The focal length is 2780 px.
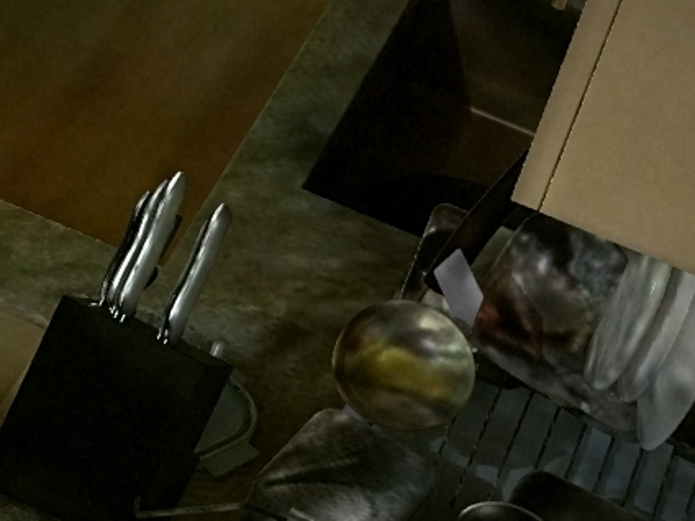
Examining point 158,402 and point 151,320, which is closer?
point 158,402

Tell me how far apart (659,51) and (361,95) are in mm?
1219

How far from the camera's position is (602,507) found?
2.317 meters

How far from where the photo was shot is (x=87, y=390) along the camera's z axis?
2.169 metres

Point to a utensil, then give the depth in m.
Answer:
[164, 203], 2.146 m

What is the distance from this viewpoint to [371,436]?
2325mm

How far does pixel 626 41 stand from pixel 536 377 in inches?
34.16

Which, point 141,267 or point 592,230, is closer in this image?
point 592,230

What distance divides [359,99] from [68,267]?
0.489 metres

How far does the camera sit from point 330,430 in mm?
2318

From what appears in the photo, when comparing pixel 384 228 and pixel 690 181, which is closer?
pixel 690 181

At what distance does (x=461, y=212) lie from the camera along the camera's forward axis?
2604 millimetres

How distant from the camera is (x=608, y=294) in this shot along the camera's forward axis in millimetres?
2460

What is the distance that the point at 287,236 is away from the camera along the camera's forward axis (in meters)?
2.653

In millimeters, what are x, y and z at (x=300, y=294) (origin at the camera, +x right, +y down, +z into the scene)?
(-44, 31, 2592)

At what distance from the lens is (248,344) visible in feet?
8.259

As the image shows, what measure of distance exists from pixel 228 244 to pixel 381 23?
1.483ft

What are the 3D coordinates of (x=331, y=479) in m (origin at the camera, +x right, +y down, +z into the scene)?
(-0.013, 0.179, 2.273)
